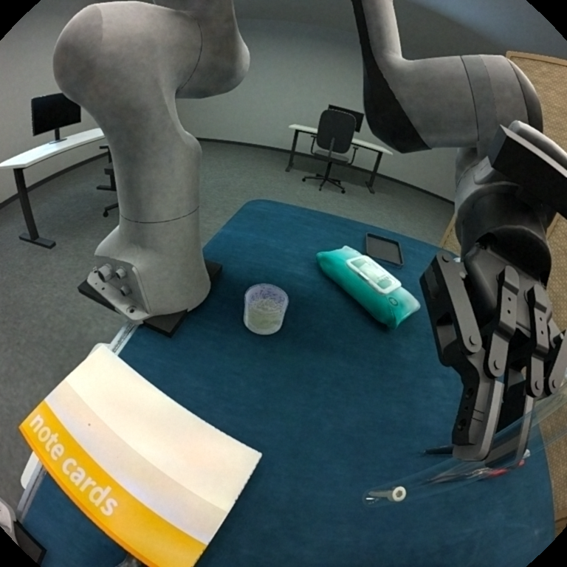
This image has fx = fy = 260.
Query: Depth check: which is nearer the camera, pixel (201, 82) or pixel (434, 277)?
Result: Pixel (434, 277)
Query: How far does the camera sit from the dark tray @ (387, 255)?
Result: Around 0.612 m
Query: Can you tell me which is farther away, pixel (196, 435) or the glass test tube @ (457, 472)?
Result: Pixel (196, 435)
Query: State how much farther from the camera pixel (168, 177) is than pixel (134, 49).
Result: Around 0.121 m
Query: Estimate how far from the lens pixel (405, 129) is.
Result: Around 0.185 m
Query: Give me the depth of pixel (149, 431).
Result: Around 0.167 m
Query: The glass test tube @ (457, 472) to the dark tray @ (387, 255), how far?
Result: Around 0.584 m
